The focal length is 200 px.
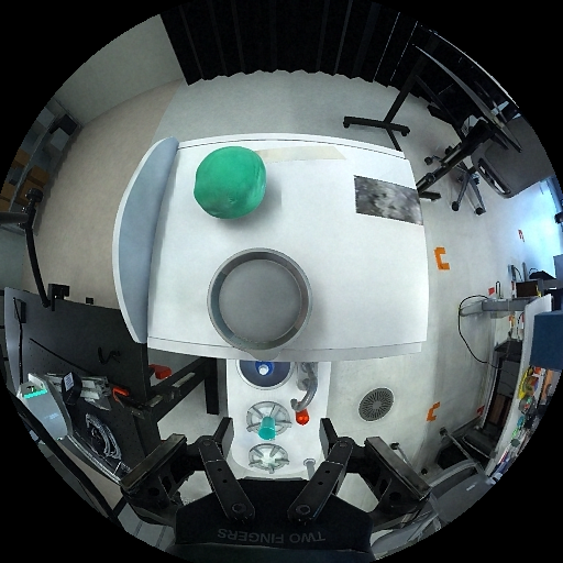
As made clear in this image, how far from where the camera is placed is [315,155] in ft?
0.64

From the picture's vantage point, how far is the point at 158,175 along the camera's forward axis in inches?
6.94

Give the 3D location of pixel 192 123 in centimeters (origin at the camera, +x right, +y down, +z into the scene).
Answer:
(-68.8, -122.7, 113.7)

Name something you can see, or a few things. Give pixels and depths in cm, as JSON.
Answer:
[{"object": "green ball", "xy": [229, 186], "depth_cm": 13.4}, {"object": "toy fridge", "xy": [140, 225], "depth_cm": 16.0}, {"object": "turquoise cup", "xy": [269, 431], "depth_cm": 47.3}, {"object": "tap spout", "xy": [304, 406], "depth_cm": 37.0}]

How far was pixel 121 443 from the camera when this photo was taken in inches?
10.08

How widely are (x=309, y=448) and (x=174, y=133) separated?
2033mm

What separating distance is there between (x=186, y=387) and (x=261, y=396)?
1.063ft

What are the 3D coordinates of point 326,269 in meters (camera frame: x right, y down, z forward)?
(0.041, -0.011, 0.182)

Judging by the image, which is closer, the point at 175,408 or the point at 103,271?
the point at 175,408

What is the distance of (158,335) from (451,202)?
1.79 metres

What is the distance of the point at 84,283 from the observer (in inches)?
39.74

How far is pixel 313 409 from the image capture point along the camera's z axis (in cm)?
52.3

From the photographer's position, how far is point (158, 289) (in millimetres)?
178

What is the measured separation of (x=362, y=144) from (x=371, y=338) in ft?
0.74

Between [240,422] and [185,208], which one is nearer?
[185,208]

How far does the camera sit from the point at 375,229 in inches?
7.34

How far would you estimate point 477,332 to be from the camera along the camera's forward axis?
973 millimetres
